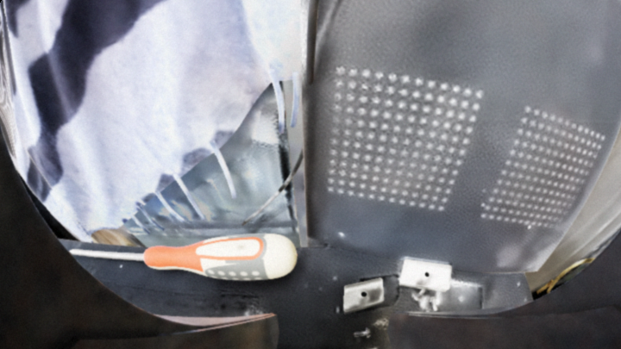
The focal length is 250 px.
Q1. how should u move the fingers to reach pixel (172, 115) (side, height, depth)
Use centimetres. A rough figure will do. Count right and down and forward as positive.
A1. [-10, -8, 8]

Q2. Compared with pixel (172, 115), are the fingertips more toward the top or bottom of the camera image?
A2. bottom

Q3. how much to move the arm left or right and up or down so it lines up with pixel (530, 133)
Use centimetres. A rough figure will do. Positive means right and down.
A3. [10, -8]

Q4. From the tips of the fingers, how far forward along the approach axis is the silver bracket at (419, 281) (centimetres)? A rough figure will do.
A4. 6

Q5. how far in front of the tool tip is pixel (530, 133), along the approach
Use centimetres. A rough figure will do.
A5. 3

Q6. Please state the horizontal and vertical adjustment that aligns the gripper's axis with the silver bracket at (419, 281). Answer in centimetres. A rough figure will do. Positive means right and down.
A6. [6, 3]

